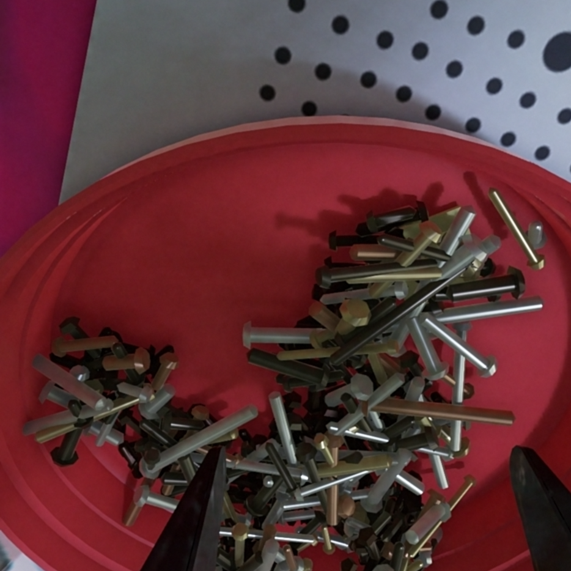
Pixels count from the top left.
The axial distance from the jaws to the surface at 405,429 is 0.8 inches.
Ignoring sideways offset, the surface at 397,223 is ahead of the fingertips along the approach axis by 1.0 inches.
The left/right displacement of the surface at 45,219 relative to the tool tip is 1.8 inches to the left.
Measured left/right from the fingertips, the surface at 405,429 sits 0.4 inches to the right.
